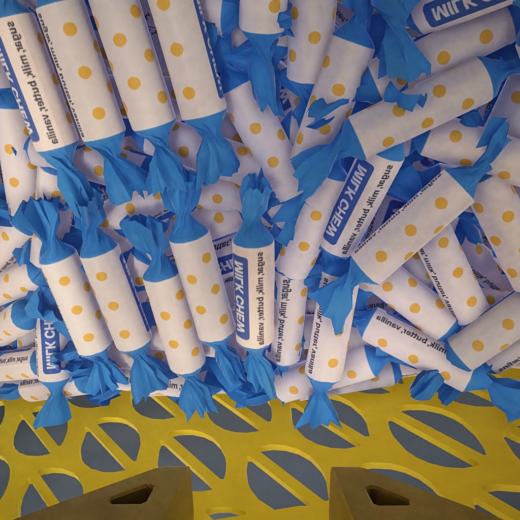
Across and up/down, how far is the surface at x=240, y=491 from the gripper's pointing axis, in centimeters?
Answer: Go 0.6 cm left and 6.5 cm down.
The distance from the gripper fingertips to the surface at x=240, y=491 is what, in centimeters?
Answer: Looks like 9.0 cm.
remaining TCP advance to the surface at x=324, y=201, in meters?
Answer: 0.083 m more.
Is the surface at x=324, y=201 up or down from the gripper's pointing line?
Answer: Move the gripper up.
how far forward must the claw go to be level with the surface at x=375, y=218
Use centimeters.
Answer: Still 9.1 cm.
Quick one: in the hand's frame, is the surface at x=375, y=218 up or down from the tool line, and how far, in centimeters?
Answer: You'd move 1.6 cm up.
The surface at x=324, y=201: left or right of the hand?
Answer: Right, that's it.
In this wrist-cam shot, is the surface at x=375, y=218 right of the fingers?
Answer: Yes.
